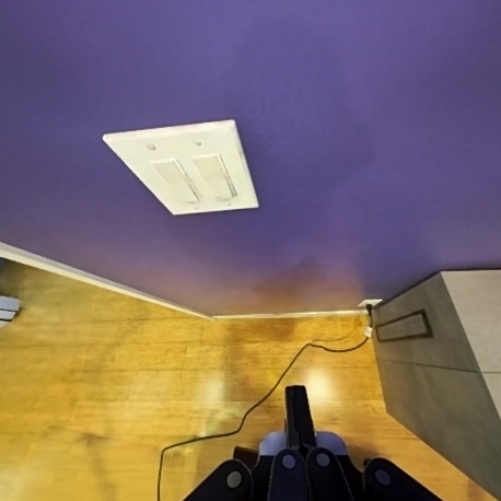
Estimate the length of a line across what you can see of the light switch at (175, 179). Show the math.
Actual span ~ 5.9 cm
Edges: (162, 162), (191, 201)
Span in the image = sqrt((191 - 162)**2 + (201 - 162)**2) = 49 px
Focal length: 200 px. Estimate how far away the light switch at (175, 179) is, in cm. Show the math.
Depth = focal length * actual span / span in the image = 200 * 5.9 / 49 = 24.1 cm
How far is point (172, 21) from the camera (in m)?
0.127
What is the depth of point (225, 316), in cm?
120.6
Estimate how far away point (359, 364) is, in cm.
107.4
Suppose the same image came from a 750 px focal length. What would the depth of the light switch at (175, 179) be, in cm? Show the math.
Depth = focal length * actual span / span in the image = 750 * 5.9 / 49 = 90.3 cm
